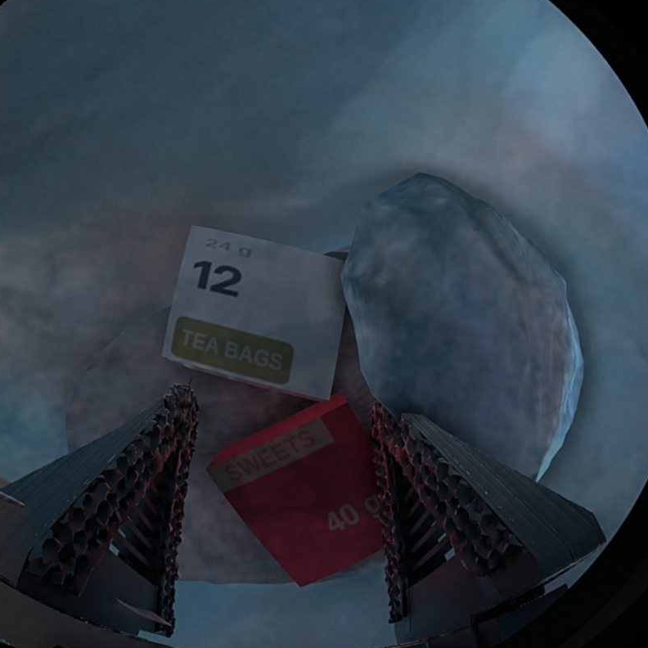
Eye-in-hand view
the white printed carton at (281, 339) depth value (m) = 0.091
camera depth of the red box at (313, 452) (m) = 0.095
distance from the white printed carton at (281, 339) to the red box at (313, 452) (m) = 0.039
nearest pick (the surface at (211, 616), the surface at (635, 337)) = surface at (635, 337)
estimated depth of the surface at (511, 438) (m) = 0.074
